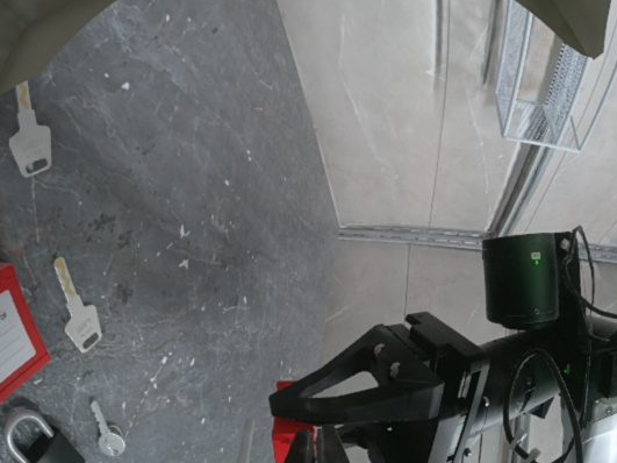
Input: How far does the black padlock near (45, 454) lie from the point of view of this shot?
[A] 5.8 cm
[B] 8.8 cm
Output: [B] 8.8 cm
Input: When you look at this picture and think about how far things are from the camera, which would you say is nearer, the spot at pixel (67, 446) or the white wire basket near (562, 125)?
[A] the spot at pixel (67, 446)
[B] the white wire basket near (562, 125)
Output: [A] the spot at pixel (67, 446)
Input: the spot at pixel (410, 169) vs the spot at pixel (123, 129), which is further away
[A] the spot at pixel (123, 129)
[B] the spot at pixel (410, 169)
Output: [B] the spot at pixel (410, 169)
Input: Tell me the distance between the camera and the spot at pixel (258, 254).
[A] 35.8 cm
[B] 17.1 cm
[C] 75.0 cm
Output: [A] 35.8 cm
